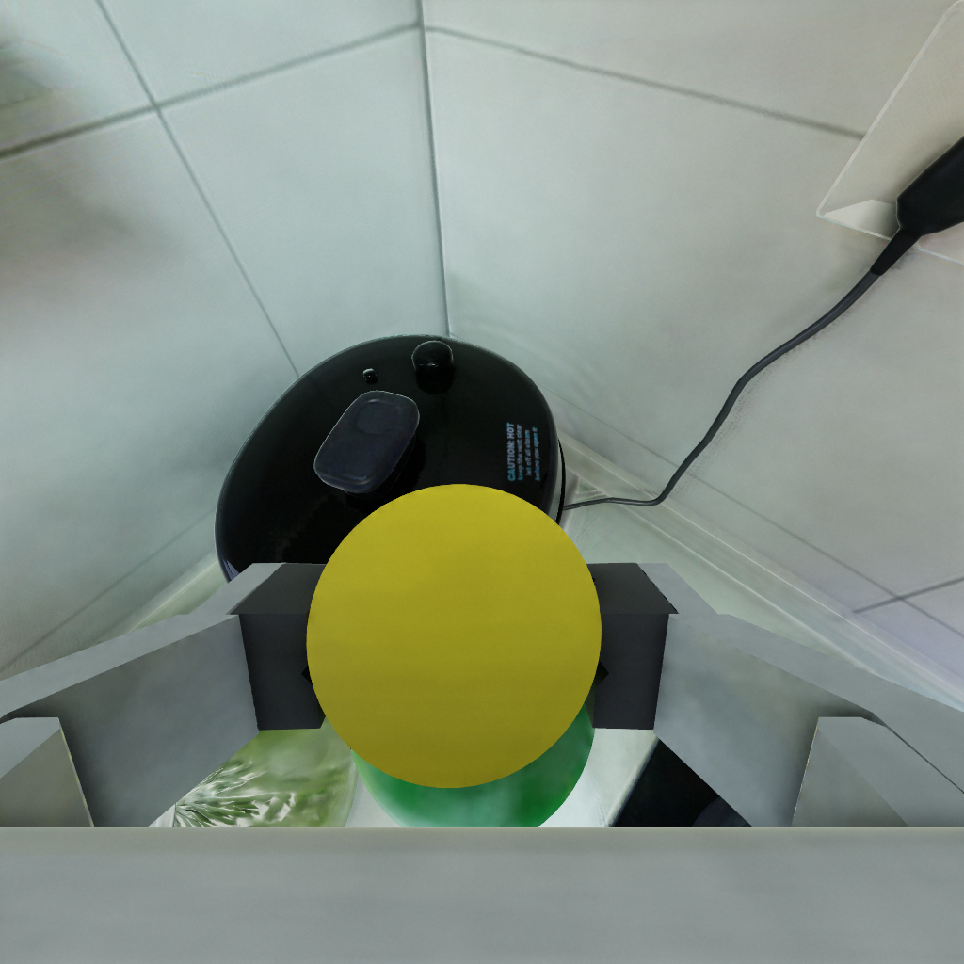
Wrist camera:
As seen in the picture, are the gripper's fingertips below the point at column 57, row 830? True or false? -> False.
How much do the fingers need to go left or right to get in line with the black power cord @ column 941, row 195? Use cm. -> 22.6 cm right.
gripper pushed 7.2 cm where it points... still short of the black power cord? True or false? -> True.
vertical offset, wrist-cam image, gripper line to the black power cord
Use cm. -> 12.2 cm up.
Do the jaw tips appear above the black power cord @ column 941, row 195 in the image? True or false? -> False.
